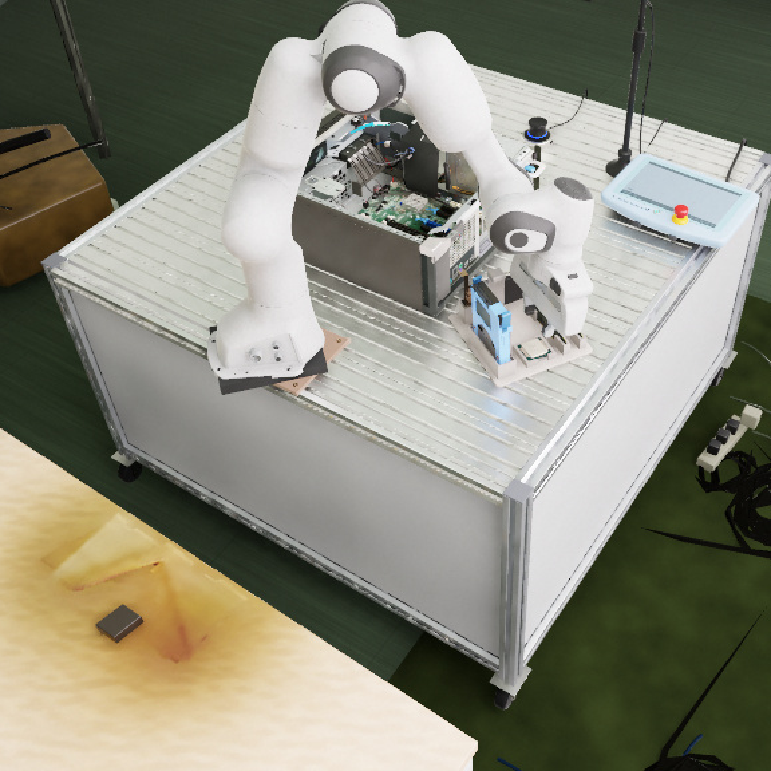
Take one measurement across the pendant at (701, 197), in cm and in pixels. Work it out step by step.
Actual size ≈ 30.2 cm
Opposite edges: (615, 210), (750, 190)
Apparent size = √((750 - 615)² + (210 - 190)²) = 136 px
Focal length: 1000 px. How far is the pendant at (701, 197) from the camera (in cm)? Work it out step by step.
Distance = focal length × actual size / apparent size = 1000 × 30.2 / 136 = 222.1 cm
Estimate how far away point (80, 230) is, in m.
3.272
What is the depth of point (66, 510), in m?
1.760
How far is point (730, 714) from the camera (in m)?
2.198
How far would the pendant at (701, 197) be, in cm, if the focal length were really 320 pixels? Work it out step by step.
Distance = focal length × actual size / apparent size = 320 × 30.2 / 136 = 71.1 cm
